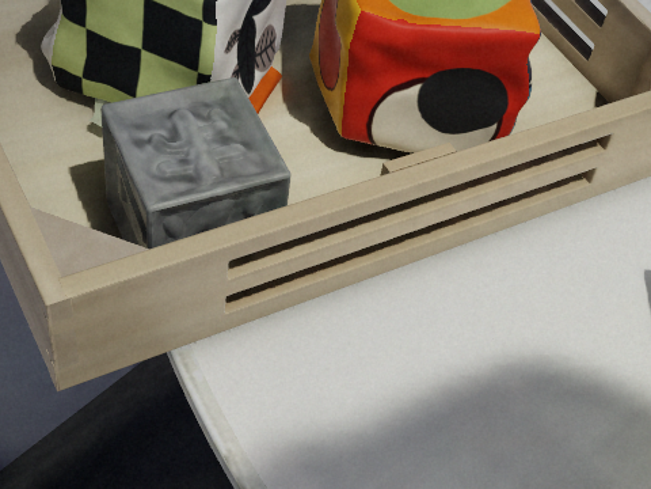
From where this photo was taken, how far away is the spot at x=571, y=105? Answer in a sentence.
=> The image puts the spot at x=571, y=105 at a depth of 49.4 cm.
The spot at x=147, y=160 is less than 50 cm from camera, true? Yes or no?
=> yes
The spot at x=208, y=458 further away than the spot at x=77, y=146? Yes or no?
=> yes
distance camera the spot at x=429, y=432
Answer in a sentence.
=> The spot at x=429, y=432 appears at a camera distance of 37.3 cm.
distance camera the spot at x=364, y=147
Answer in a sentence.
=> The camera sees the spot at x=364, y=147 at a depth of 45.9 cm.
